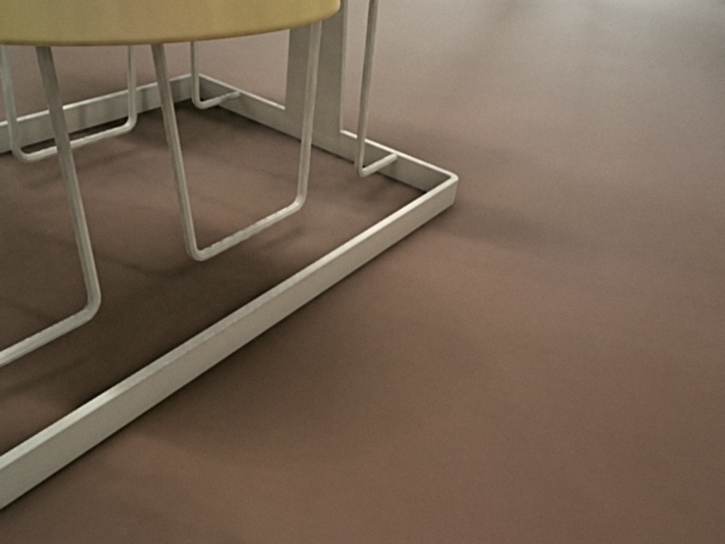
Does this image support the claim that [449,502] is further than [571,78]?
No

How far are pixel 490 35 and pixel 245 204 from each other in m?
0.274

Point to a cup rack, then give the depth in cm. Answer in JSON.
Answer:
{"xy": [88, 424], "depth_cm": 13.3}

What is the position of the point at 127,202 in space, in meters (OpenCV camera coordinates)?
(-0.072, -0.021, 0.217)

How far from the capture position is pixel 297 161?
0.255 metres

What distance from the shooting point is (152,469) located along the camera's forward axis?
0.135 metres

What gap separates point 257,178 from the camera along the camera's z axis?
0.790ft

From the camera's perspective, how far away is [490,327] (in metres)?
0.185

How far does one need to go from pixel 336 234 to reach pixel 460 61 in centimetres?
20.6

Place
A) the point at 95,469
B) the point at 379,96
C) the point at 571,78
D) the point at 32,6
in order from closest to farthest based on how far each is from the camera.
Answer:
the point at 32,6 → the point at 95,469 → the point at 379,96 → the point at 571,78

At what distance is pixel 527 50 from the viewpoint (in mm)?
419

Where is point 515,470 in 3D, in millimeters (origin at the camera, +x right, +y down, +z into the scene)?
(32, 41, 145)

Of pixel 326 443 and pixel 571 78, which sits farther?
pixel 571 78

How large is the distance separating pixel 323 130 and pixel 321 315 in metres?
0.102

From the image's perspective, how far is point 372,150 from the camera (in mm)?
252

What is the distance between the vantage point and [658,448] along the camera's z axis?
156 millimetres

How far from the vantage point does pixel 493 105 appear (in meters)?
0.330

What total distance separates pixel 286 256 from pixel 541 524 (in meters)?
0.102
